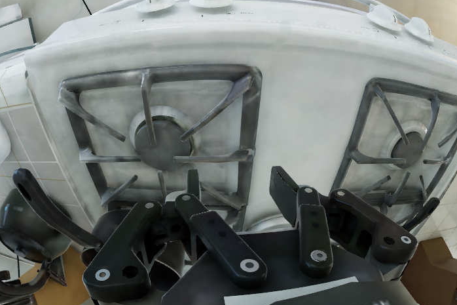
Question: How far left/right, up/down and in/out from the fingertips is the stove knob at (421, 29)?
Answer: right by 12.4 in / up by 7.0 in / forward by 4.5 in

Question: What direction, left or right, puts the gripper in line with the dark kettle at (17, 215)?
Answer: left

Question: Looking at the fingertips, which is closer: the point at (339, 152) or the burner grate at (249, 74)?
Answer: the burner grate at (249, 74)

Question: Does the point at (65, 212) sit on the left-hand side of the gripper in this picture? Write 1 for yes and 0 for no.
Answer: 1

Question: My fingers vs the point at (264, 174): how far apart, left to right?
Answer: right by 3.2 in

Question: How far ahead along the tool axis is the dark kettle from the TCP?
Answer: 6.6 in

